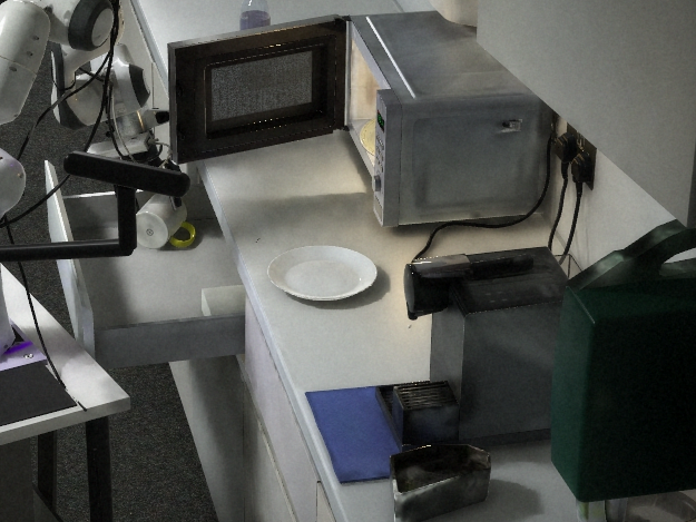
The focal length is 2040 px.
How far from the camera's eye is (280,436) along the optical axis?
3.36m

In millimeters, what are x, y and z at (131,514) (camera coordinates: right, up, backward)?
(-468, -550, -4412)

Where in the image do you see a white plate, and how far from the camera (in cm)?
[301,266], 352.8 cm

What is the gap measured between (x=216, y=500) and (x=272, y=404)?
31.93 inches

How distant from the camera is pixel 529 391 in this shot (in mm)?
3023

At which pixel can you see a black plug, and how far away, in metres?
(579, 164), 3.446 metres

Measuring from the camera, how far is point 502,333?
296.1 cm

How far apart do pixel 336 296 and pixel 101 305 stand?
57.9 cm

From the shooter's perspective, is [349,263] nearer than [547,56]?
No

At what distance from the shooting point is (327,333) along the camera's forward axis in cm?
334.3

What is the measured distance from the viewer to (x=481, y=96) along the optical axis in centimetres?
357.0

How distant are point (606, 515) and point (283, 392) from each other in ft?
2.44

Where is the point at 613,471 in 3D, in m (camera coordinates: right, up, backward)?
(0.311, -0.247, -2.389)

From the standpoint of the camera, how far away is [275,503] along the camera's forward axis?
3.46 m

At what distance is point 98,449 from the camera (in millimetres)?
3475

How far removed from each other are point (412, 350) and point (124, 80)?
2.904ft

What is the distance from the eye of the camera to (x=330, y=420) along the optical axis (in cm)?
310.5

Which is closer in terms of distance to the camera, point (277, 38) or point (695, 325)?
point (695, 325)

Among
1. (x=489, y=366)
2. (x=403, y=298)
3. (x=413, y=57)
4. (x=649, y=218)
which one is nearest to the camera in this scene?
(x=489, y=366)

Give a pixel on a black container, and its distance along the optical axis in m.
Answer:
[461, 479], 2.888 m

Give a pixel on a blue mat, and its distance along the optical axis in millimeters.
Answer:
(337, 421), 3103 millimeters
